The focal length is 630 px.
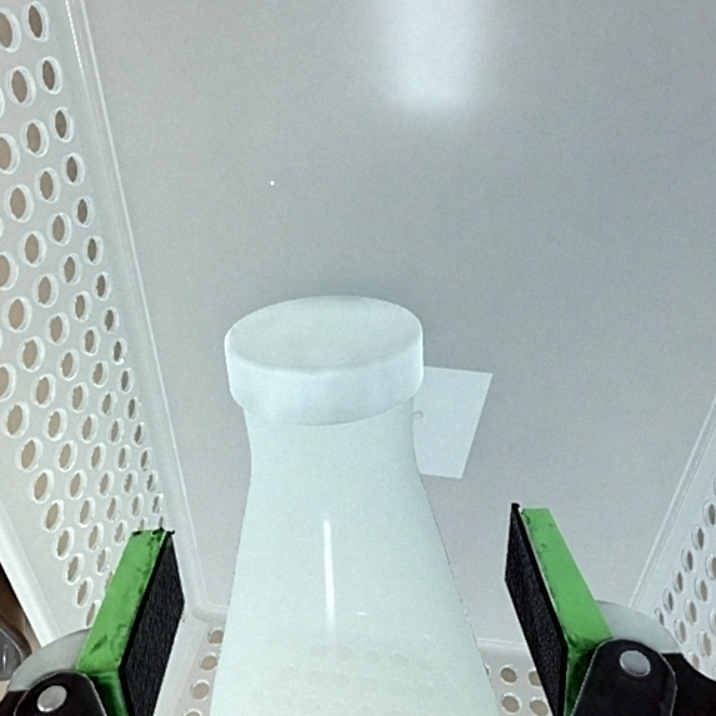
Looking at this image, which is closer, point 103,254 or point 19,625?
point 103,254

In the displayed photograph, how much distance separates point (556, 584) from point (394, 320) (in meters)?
0.077

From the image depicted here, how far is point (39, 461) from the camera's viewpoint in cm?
16.7

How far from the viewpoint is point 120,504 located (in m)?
0.214

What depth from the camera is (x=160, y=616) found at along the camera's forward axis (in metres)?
0.128

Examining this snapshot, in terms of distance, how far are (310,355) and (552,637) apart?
7.8 centimetres

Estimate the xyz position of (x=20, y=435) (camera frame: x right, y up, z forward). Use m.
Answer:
(-0.086, -0.020, 0.158)

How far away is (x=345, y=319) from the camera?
0.172 m

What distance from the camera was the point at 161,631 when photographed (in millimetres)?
129

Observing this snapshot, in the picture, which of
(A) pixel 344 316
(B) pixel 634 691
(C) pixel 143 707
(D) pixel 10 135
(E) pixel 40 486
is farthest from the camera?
(E) pixel 40 486

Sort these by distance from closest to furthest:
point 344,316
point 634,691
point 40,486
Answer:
1. point 634,691
2. point 344,316
3. point 40,486

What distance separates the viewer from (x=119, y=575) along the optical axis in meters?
0.126

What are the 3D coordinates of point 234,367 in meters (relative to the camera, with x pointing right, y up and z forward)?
(-0.031, -0.002, 0.156)

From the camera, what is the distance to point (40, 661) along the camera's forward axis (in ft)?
0.363

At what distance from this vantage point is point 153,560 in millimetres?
130

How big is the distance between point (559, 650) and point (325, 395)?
69 millimetres

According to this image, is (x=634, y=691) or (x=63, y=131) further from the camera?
(x=63, y=131)

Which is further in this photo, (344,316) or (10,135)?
(344,316)

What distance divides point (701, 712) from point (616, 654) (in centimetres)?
1.4

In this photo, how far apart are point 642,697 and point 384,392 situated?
79 mm

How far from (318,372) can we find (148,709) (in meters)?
0.074

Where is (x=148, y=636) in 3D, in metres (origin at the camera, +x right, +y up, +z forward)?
(-0.040, -0.053, 0.120)

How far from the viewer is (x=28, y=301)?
155 mm
